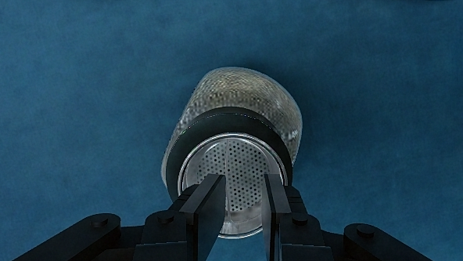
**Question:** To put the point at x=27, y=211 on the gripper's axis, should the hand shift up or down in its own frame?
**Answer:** Down

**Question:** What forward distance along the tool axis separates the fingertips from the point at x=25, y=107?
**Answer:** Approximately 13.0 centimetres

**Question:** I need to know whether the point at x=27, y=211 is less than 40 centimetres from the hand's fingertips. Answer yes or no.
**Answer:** Yes

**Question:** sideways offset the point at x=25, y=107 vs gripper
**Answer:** 16.2 centimetres left

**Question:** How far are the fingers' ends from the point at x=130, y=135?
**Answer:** Approximately 15.6 centimetres

